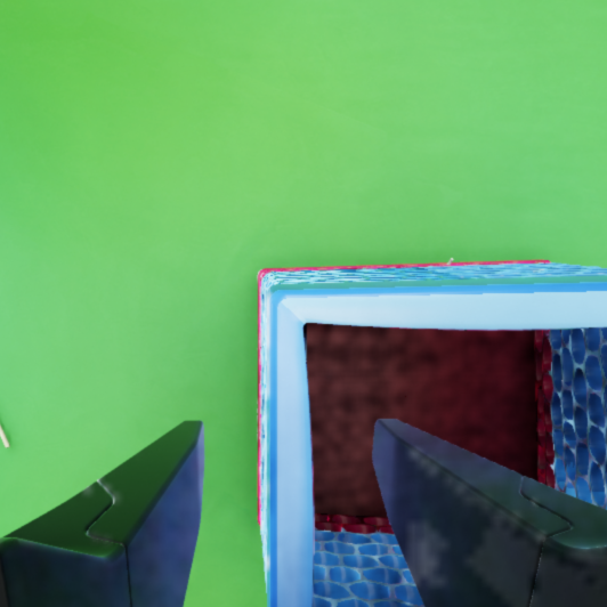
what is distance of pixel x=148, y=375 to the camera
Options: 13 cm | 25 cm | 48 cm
25 cm

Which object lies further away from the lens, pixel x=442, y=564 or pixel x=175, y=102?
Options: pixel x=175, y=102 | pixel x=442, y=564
pixel x=175, y=102

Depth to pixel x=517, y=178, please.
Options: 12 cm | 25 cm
25 cm

